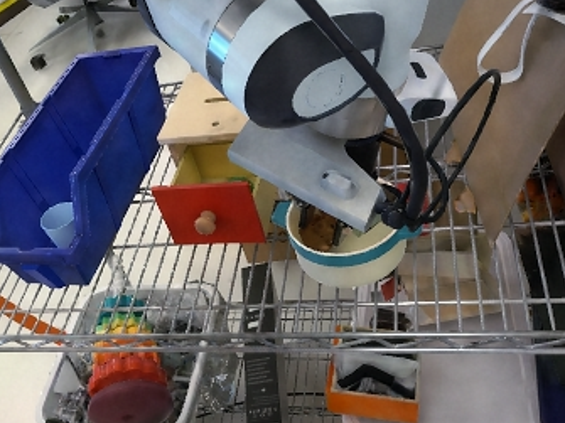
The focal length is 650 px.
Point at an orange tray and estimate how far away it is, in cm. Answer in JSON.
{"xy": [403, 410], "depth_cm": 98.1}
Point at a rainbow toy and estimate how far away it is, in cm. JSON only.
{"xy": [107, 406], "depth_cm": 111.7}
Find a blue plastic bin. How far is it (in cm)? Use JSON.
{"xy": [112, 150], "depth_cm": 83.0}
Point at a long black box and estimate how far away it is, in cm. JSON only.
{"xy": [263, 378], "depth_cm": 120.0}
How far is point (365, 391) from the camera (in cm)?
99.1
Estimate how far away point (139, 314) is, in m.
1.297
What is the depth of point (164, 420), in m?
1.199
